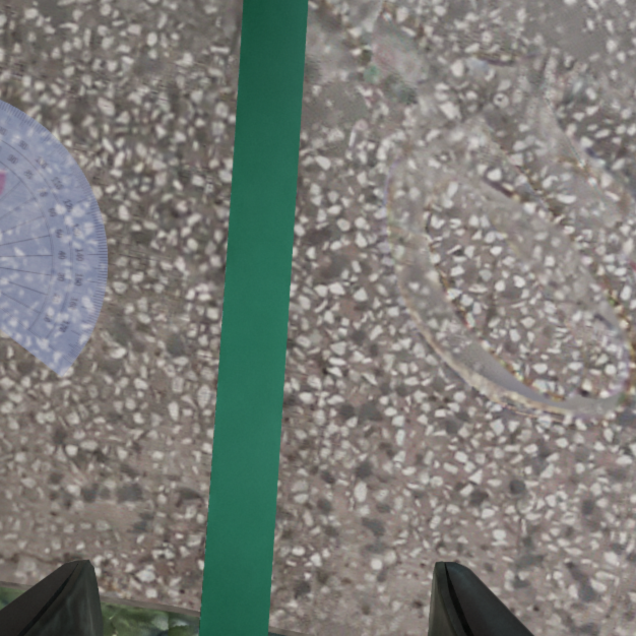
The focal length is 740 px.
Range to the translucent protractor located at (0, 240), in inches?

8.5

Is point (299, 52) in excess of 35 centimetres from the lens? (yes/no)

no

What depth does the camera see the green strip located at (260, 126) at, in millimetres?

178

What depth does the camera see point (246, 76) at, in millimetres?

177

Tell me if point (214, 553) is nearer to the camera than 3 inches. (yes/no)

no

